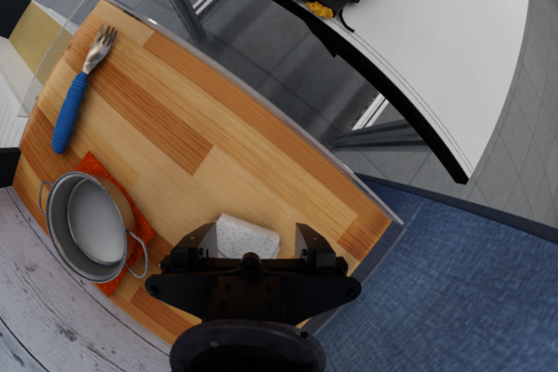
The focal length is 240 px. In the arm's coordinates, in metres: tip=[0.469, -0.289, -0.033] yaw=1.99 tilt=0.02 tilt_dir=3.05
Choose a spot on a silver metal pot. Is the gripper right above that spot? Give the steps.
Silver metal pot: pixel (97, 224)
Where the gripper would land: (257, 224)
Gap right in the image: about -0.159 m
Gap up in the image: about -0.003 m
Image right, in the arm's axes = (cos(yaw), sin(yaw)) = (cos(1.99), sin(1.99)) = (-0.407, 0.913)
Image up, in the arm's axes = (-sin(yaw), cos(yaw)) = (-0.913, -0.407)
Move = gap right * image right + gap up * image up = -0.159 * (-0.407, 0.913) + (-0.003) * (-0.913, -0.407) = (0.067, -0.144) m
Target = tip + move = (0.469, -0.289) + (0.067, -0.144) = (0.536, -0.433) m
Length of the move = sqrt(0.067^2 + (-0.144)^2) = 0.159 m
Lined up (within 0.02 m)? 0.159 >= 0.02, so no
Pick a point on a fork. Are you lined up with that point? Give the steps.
Fork: pixel (89, 63)
Where the gripper would land: (257, 224)
Gap right in the image: about -0.170 m
Gap up in the image: about 0.159 m
Image right, in the arm's axes = (cos(yaw), sin(yaw)) = (cos(1.99), sin(1.99)) = (-0.407, 0.913)
Image up, in the arm's axes = (-sin(yaw), cos(yaw)) = (-0.913, -0.407)
Move = gap right * image right + gap up * image up = -0.170 * (-0.407, 0.913) + 0.159 * (-0.913, -0.407) = (-0.076, -0.220) m
Target = tip + move = (0.469, -0.289) + (-0.076, -0.220) = (0.393, -0.509) m
Length of the move = sqrt((-0.076)^2 + (-0.220)^2) = 0.233 m
Lined up (within 0.02 m)? 0.233 >= 0.02, so no
